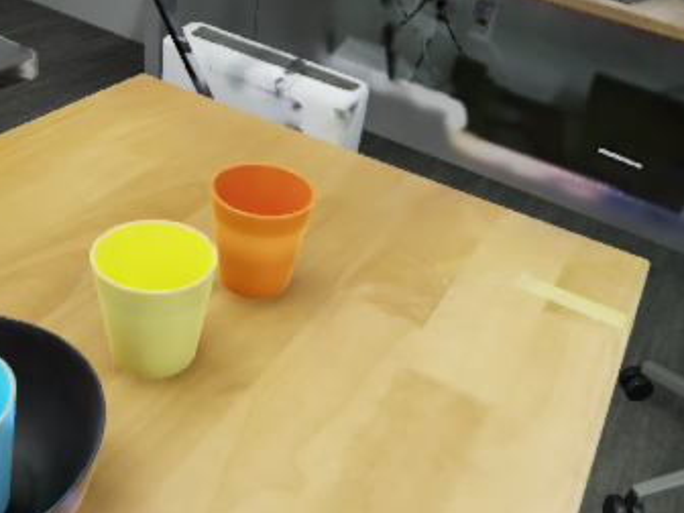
With the spot at x=320, y=218 as zero, what's the depth of the spot at x=216, y=112?
(A) 5.6 inches
(B) 10.4 inches
(C) 3.0 inches
(D) 19.4 inches
A
What's the camera-distance offset of the orange cup @ x=273, y=229 beyond the yellow cup @ x=153, y=320?
(A) 1.4 inches
(B) 6.3 inches
(C) 2.9 inches
C
What's the distance from my viewpoint to the spot at x=613, y=432?
(A) 213.9 inches
(B) 62.9 inches
(C) 116.0 inches
(D) 34.1 inches
B
Work out how far the spot at x=82, y=481 is from the camera's viewpoint.
(A) 30.4 inches
(B) 14.4 inches
(C) 6.8 inches
(D) 3.2 inches
B
